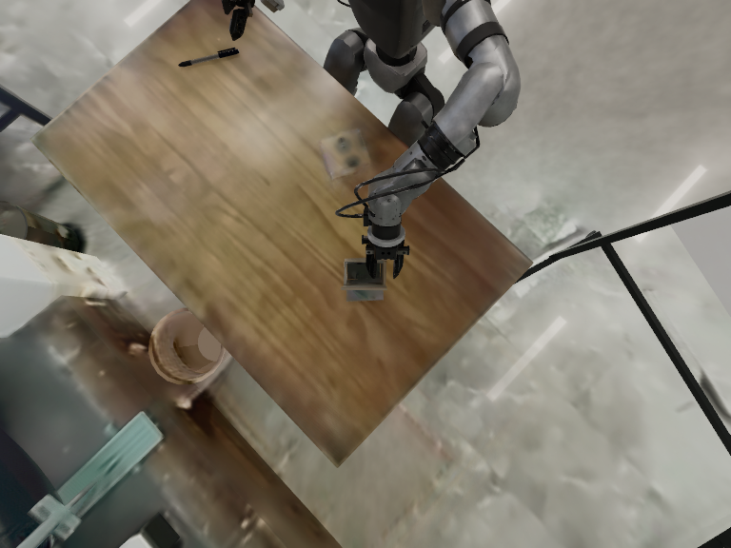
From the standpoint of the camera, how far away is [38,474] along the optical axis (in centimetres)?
113.3

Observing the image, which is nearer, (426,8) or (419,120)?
(426,8)

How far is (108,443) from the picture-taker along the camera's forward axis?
1.174 meters

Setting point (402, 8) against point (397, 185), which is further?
point (402, 8)

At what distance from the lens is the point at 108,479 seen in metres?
1.162

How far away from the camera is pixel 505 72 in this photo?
45.0 cm

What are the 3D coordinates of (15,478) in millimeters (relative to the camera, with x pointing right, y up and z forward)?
(-1014, -592, 1075)

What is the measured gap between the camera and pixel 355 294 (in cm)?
78.9

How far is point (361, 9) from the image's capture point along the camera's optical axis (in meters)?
0.681

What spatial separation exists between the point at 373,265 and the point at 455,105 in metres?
0.294

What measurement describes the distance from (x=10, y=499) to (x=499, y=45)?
1570mm

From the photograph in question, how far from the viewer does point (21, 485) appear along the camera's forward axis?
3.519 ft

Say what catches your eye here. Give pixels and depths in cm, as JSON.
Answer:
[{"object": "teal flat mop", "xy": [140, 432], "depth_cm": 117.6}]

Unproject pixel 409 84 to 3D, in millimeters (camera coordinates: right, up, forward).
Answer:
(108, 462, 901)

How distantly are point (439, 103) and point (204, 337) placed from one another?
1.233 m

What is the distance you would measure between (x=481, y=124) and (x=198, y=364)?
1.328 m

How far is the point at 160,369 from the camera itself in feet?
4.081

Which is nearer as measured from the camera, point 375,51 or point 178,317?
point 375,51
